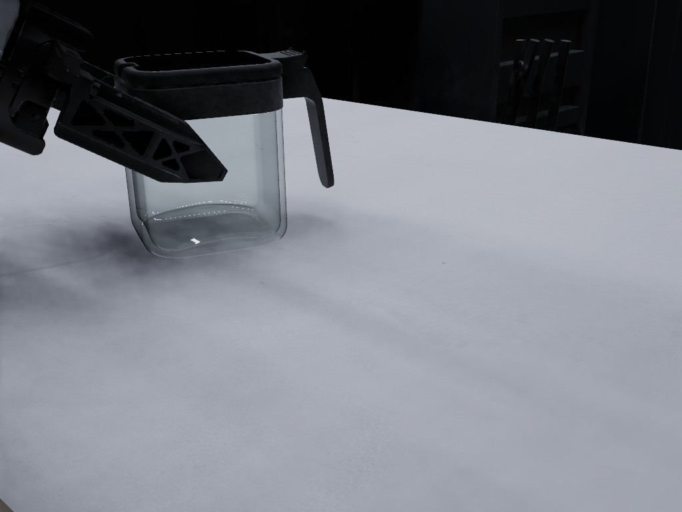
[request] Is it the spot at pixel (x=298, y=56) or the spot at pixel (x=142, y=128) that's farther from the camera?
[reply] the spot at pixel (x=298, y=56)
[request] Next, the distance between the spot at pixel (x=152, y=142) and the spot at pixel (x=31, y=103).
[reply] approximately 0.068m
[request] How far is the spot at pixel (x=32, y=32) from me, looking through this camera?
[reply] approximately 0.350m
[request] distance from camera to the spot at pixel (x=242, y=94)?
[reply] approximately 0.379m
